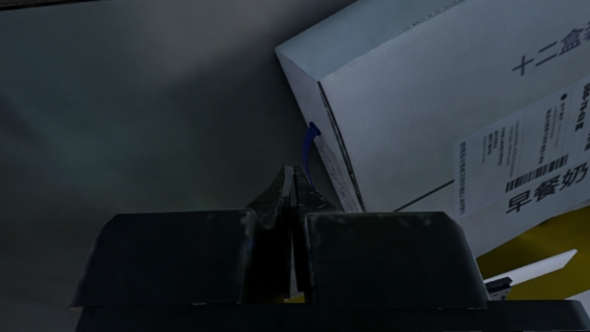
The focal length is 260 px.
**How big is the gap between the gripper tips and pixel <62, 151>?**
17.7 centimetres

**lateral delta fingertips to pixel <525, 23>**
right 11.6 centimetres

**What forward distance along the gripper's pointing direction separates the fingertips from pixel <525, 23>?**
5.0 centimetres

**Work out how far pixel <494, 77> is from the camera's viewpoint.**
14.2 centimetres

**Is pixel <494, 77> to your left, gripper-wise?**
no

